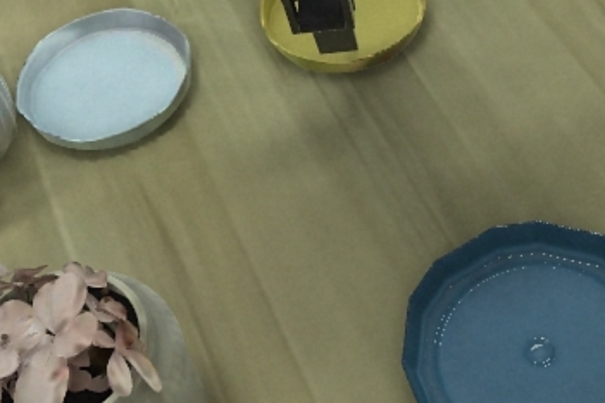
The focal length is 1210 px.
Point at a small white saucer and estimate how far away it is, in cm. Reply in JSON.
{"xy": [130, 93], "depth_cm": 75.9}
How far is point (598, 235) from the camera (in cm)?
64.1
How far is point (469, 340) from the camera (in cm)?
62.6
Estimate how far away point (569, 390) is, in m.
0.60
